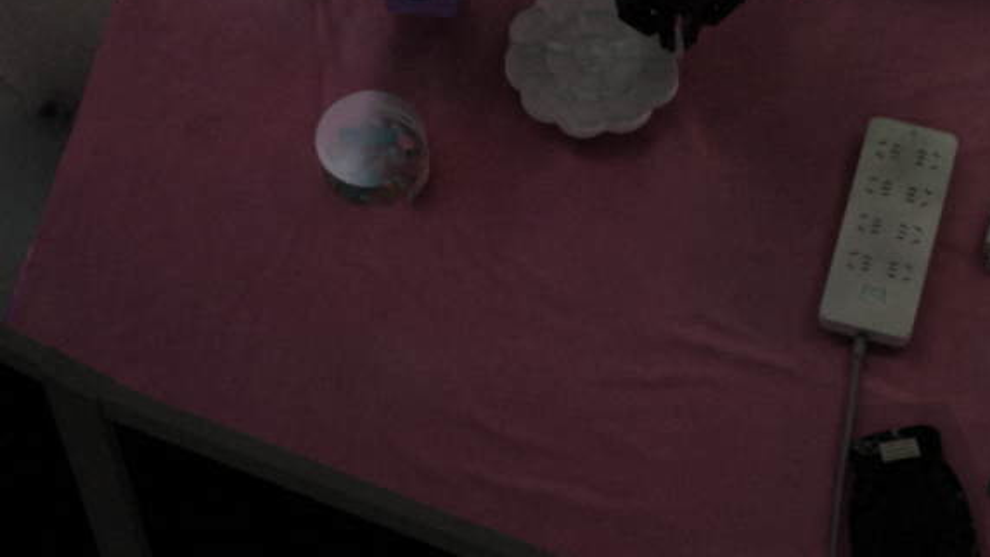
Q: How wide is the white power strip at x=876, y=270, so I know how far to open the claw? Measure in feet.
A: Approximately 0.3 ft
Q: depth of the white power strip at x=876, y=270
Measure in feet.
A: Approximately 10.5 ft
